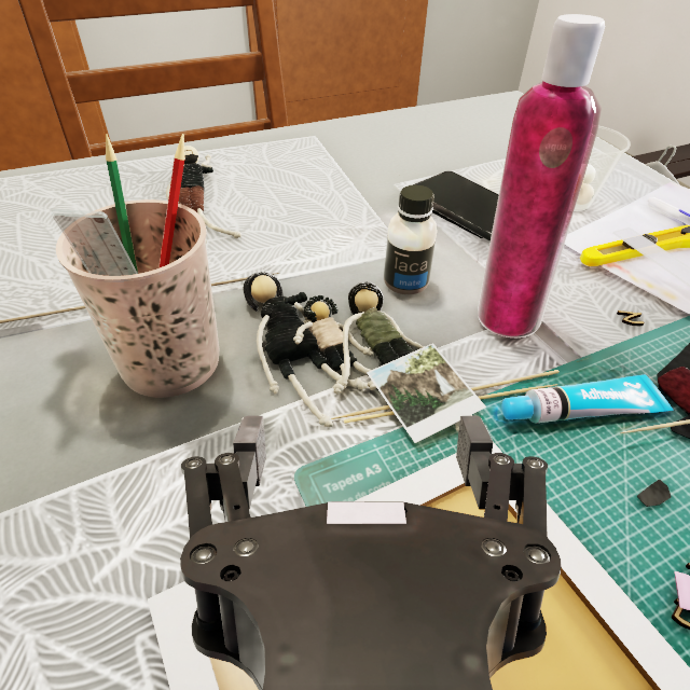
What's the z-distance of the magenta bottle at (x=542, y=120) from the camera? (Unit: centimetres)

The magenta bottle at (x=542, y=120) sits about 33.6 cm away.

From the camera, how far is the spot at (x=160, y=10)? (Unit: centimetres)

Approximately 85.5 cm.

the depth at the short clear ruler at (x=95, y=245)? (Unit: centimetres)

Looks like 30.0 cm.

